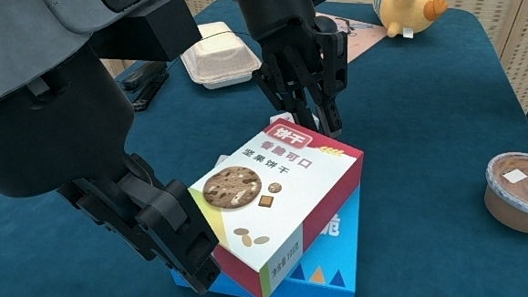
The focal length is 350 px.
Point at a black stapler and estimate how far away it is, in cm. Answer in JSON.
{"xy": [153, 87], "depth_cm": 61.2}
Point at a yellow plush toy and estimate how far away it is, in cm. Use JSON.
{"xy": [405, 8], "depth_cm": 69.9}
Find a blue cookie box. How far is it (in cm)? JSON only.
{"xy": [334, 262], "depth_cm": 29.7}
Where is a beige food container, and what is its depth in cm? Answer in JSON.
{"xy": [228, 82], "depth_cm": 61.4}
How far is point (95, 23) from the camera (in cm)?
15.5
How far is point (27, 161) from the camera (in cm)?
14.8
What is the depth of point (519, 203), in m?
0.341
